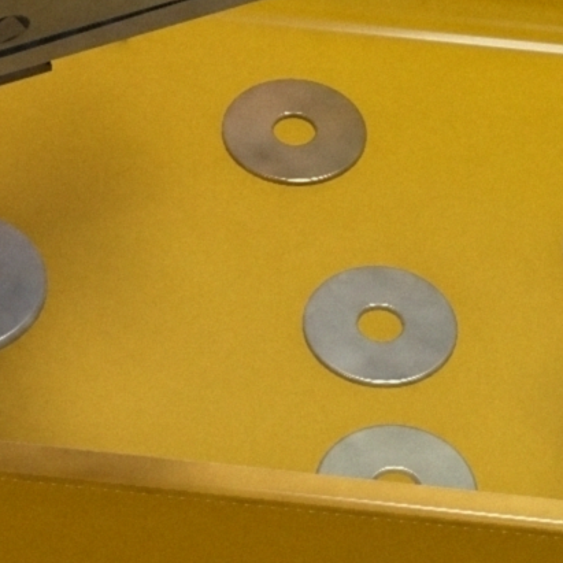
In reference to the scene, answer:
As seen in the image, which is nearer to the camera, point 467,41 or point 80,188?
point 80,188

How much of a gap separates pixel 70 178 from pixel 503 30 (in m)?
0.08

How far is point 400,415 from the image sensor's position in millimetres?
385

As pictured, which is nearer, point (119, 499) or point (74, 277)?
point (119, 499)

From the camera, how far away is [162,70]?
1.417ft

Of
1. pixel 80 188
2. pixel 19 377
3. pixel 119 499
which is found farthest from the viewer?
pixel 80 188

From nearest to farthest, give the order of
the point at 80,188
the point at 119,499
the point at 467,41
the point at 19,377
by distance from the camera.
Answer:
the point at 119,499
the point at 19,377
the point at 80,188
the point at 467,41

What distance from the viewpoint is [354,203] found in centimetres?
41.4

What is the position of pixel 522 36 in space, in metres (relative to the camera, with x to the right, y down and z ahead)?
(0.043, -0.043, 0.440)

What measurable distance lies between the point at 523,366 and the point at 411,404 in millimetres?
20

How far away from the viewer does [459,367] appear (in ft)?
1.28

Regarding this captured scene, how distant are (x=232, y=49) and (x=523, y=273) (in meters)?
0.07

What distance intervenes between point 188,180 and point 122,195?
1.1 cm

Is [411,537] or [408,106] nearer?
[411,537]

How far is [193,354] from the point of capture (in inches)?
15.38

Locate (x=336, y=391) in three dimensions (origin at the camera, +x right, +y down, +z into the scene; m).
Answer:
(0.009, 0.017, 0.387)

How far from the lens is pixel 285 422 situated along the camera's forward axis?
38.3 centimetres

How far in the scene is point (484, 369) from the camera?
15.43 inches

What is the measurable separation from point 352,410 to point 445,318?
0.078ft

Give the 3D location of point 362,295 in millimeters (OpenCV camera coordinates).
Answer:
(13, 2, 399)

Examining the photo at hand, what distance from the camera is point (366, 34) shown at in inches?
17.33

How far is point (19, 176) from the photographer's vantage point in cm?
41.4

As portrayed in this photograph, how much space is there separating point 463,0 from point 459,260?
2.24 inches
